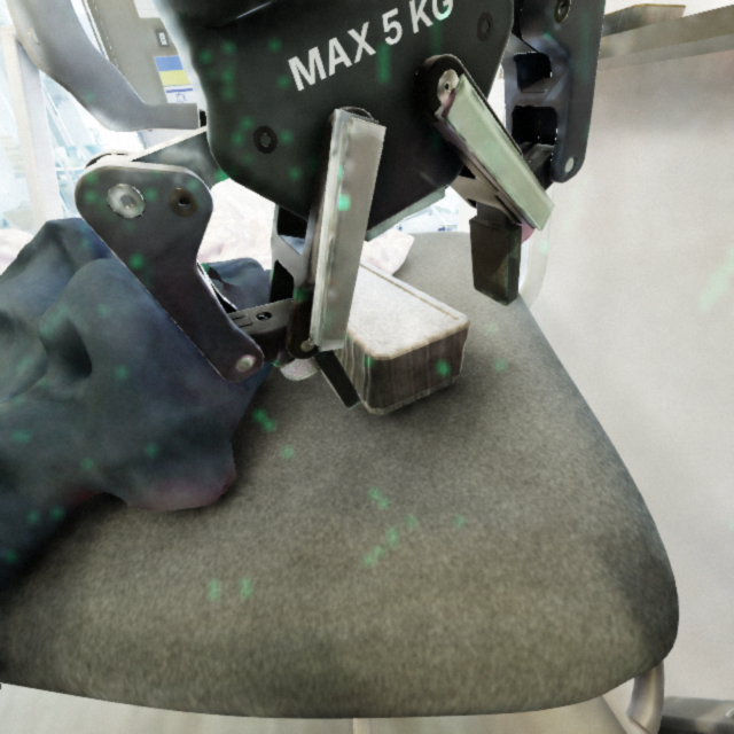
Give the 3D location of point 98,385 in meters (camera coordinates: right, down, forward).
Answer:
(-0.102, 0.007, 0.130)

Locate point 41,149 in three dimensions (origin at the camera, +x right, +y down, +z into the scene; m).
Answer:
(-0.353, -0.236, 0.371)

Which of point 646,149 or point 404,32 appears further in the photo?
point 646,149

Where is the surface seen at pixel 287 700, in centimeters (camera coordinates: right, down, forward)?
(-2.6, 10.8, 11.1)

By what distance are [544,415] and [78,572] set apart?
0.198 m

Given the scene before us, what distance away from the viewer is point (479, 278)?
160 millimetres

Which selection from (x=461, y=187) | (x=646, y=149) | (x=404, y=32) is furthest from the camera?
(x=646, y=149)

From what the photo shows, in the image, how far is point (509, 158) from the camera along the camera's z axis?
0.099 metres

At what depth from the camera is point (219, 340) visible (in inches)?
3.69

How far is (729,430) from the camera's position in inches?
12.97

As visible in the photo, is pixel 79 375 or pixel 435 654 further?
pixel 79 375

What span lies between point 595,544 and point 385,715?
8.8 centimetres

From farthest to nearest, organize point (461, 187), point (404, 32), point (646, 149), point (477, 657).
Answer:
point (646, 149) > point (461, 187) > point (477, 657) > point (404, 32)

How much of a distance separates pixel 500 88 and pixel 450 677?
66.0 cm

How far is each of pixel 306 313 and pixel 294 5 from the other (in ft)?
0.211

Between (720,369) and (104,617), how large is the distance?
1.585ft

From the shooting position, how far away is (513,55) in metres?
0.108

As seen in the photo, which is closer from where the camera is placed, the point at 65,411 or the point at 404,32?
the point at 404,32

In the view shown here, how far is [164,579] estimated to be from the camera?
12.7 centimetres

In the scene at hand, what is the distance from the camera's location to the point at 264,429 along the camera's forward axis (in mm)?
173

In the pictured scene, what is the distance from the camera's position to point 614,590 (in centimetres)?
10.4

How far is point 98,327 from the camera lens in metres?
0.126

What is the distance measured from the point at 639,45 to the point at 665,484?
43.5cm
